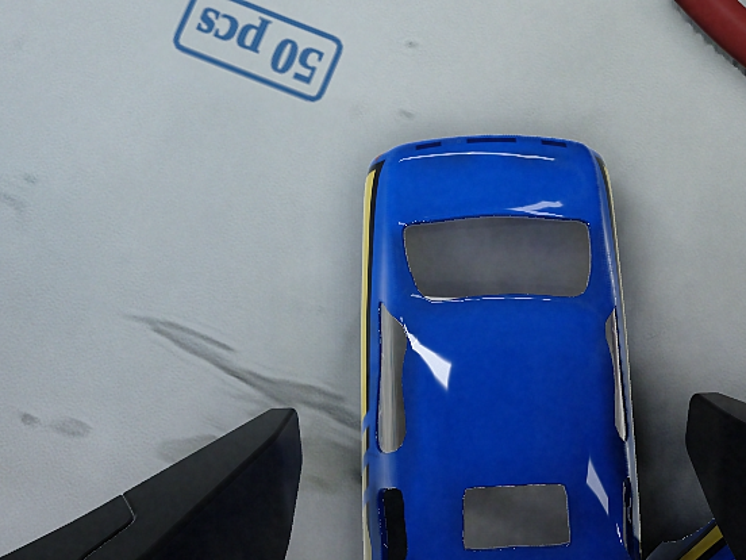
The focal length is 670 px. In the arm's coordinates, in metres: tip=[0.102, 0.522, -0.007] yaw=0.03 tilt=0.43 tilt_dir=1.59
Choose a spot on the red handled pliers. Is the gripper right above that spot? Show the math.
Red handled pliers: pixel (738, 27)
Where the gripper would land: (482, 420)
Gap right in the image ≈ 0.056 m
Gap up in the image ≈ 0.080 m
Image right, in the arm's axes = (cos(yaw), sin(yaw)) = (cos(0.03), sin(0.03)) = (1.000, 0.030)
Image up, in the arm's axes = (-sin(yaw), cos(yaw)) = (-0.030, 1.000)
Move = gap right × image right + gap up × image up = 0.056 × (1.000, 0.030) + 0.080 × (-0.030, 1.000) = (0.054, 0.082) m
Target = tip + move = (0.102, 0.522) + (0.054, 0.082) = (0.156, 0.604) m
Distance to move = √(0.054² + 0.082²) = 0.098 m
Lined up (within 0.02 m)? 0.098 ≥ 0.02, so no
